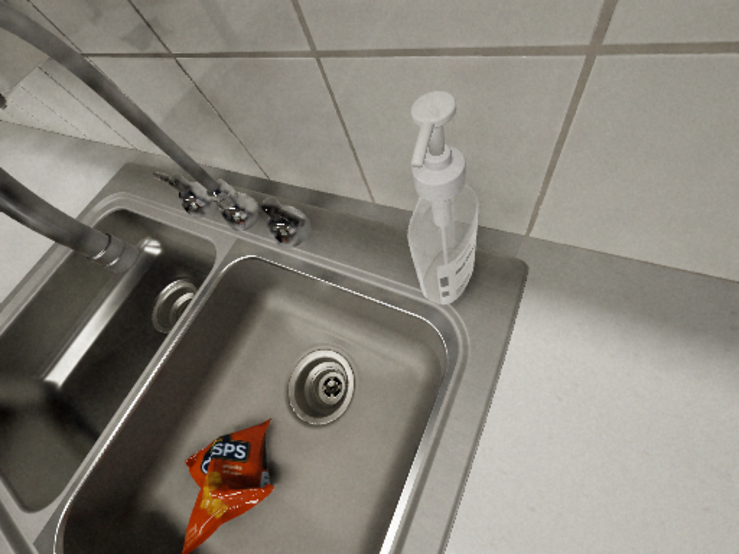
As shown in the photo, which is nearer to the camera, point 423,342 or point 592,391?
point 592,391

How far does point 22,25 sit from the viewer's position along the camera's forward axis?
0.229 m

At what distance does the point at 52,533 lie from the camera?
0.354 meters

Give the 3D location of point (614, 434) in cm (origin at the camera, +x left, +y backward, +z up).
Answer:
(-20.8, -25.5, -13.4)

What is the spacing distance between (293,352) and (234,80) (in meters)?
0.388

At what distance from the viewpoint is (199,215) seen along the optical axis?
1.662 feet

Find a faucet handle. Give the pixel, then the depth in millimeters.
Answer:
[272,208], 383 millimeters

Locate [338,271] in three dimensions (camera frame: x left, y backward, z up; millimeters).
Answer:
(42, -403, 7)

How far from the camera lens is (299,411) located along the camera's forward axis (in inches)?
18.37

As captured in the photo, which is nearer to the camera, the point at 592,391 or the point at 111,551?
the point at 592,391

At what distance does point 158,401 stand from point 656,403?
57.6 cm

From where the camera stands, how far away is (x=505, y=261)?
0.338 m

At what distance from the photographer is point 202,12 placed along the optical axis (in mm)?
268

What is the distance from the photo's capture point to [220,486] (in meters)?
0.380

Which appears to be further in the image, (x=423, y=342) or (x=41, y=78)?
(x=41, y=78)

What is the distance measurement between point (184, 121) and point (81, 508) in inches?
21.33

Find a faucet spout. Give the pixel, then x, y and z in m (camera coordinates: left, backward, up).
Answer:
(72, 58), at (0.262, -0.264, 0.193)

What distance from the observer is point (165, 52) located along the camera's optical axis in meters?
0.338

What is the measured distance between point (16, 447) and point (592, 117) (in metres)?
0.834

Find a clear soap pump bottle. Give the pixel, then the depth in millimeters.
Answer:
(443,201), 204 millimeters
